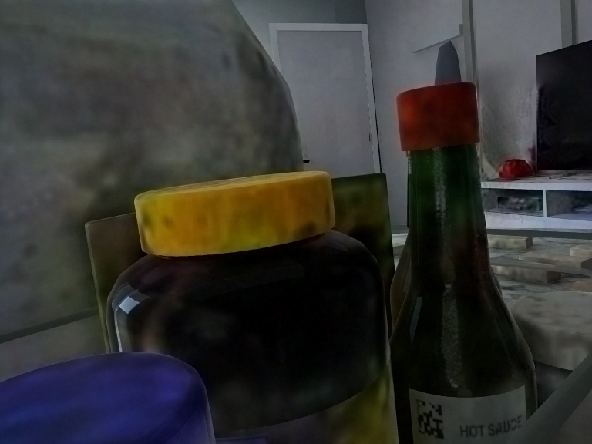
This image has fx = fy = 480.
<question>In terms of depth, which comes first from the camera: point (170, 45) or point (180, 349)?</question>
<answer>Looks like point (180, 349).</answer>
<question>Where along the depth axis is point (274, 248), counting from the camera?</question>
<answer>It's 12.0cm away.</answer>
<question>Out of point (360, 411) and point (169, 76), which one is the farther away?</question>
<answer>It's point (169, 76).</answer>
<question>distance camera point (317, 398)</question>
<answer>Estimated at 11.1cm.</answer>
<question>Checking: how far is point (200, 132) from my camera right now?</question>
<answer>The camera is 18.2cm from point (200, 132).</answer>
